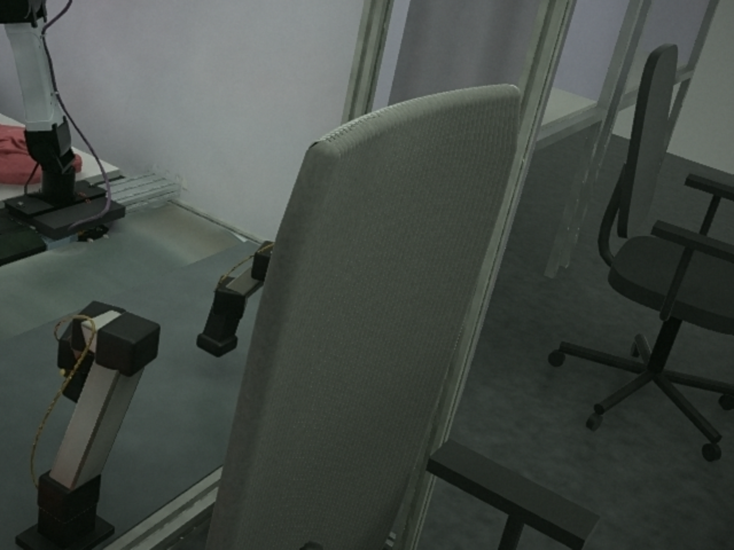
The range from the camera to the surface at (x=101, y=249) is 179 cm.
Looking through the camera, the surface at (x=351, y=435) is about 125 cm away.
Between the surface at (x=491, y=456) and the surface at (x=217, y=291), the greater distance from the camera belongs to the surface at (x=491, y=456).
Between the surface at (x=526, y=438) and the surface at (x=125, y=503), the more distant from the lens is the surface at (x=526, y=438).
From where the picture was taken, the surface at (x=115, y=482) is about 122 cm away.
